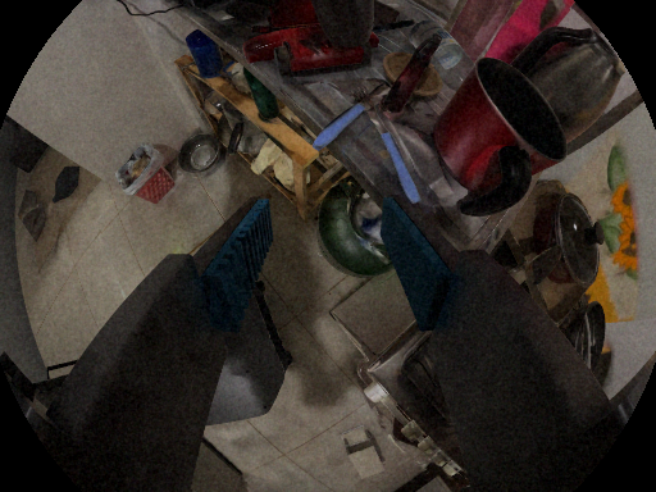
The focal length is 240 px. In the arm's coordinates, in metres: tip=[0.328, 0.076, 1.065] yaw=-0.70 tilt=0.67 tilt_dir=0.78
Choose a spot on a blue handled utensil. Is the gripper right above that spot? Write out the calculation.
Blue handled utensil: at (401, 168)
Going straight down, the gripper lands at: (311, 281)
Gap right in the image: about 0.105 m
Gap up in the image: about 0.112 m
Image right, in the arm's axes = (cos(yaw), sin(yaw)) = (cos(-0.70), sin(-0.70)) = (0.765, -0.644)
Image up, in the arm's axes = (-sin(yaw), cos(yaw)) = (0.644, 0.765)
Move = gap right * image right + gap up * image up = 0.105 * (0.765, -0.644) + 0.112 * (0.644, 0.765) = (0.152, 0.018) m
New position = tip + move = (0.328, 0.076) + (0.152, 0.018) = (0.480, 0.094) m
Distance to move = sqrt(0.152^2 + 0.018^2) = 0.153 m
Lined up (within 0.02 m)? 0.153 >= 0.02, so no
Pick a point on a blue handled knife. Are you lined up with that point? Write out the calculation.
Blue handled knife: at (326, 135)
Going straight down, the gripper lands at: (311, 281)
Gap right in the image: about 0.013 m
Gap up in the image: about 0.149 m
Image right, in the arm's axes = (cos(yaw), sin(yaw)) = (cos(-0.70), sin(-0.70)) = (0.765, -0.644)
Image up, in the arm's axes = (-sin(yaw), cos(yaw)) = (0.644, 0.765)
Move = gap right * image right + gap up * image up = 0.013 * (0.765, -0.644) + 0.149 * (0.644, 0.765) = (0.106, 0.106) m
New position = tip + move = (0.328, 0.076) + (0.106, 0.106) = (0.434, 0.182) m
Distance to move = sqrt(0.106^2 + 0.106^2) = 0.150 m
Lined up (within 0.02 m)? 0.150 >= 0.02, so no
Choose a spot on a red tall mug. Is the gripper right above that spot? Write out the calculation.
Red tall mug: at (502, 149)
Going straight down, the gripper lands at: (311, 281)
Gap right in the image: about 0.175 m
Gap up in the image: about 0.091 m
Image right, in the arm's axes = (cos(yaw), sin(yaw)) = (cos(-0.70), sin(-0.70)) = (0.765, -0.644)
Image up, in the arm's axes = (-sin(yaw), cos(yaw)) = (0.644, 0.765)
Move = gap right * image right + gap up * image up = 0.175 * (0.765, -0.644) + 0.091 * (0.644, 0.765) = (0.192, -0.043) m
New position = tip + move = (0.328, 0.076) + (0.192, -0.043) = (0.520, 0.033) m
Distance to move = sqrt(0.192^2 + (-0.043)^2) = 0.197 m
Lined up (within 0.02 m)? 0.197 >= 0.02, so no
